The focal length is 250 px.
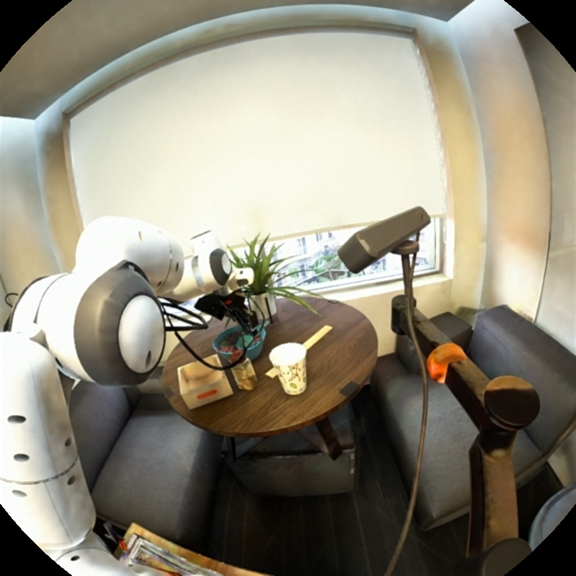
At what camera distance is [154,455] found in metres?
1.021

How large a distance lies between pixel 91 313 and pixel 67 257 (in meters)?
1.914

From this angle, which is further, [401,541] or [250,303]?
[250,303]

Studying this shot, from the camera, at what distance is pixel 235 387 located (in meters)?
0.646

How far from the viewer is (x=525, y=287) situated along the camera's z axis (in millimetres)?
1029

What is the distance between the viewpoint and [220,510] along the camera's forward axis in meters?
1.009

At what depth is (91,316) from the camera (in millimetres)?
144

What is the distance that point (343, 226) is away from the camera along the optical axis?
1392 millimetres

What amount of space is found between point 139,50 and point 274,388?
1.981m

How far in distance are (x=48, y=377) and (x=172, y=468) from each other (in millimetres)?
1273

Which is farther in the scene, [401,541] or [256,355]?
[256,355]

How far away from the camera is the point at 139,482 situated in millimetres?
844

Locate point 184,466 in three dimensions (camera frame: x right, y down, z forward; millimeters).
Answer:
(-534, 923, 975)

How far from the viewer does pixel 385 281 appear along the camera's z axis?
158.2 cm

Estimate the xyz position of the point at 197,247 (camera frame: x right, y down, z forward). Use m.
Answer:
(-0.219, -0.097, 0.570)

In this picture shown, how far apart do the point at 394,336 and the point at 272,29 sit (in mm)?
2156

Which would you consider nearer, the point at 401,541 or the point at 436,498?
the point at 401,541
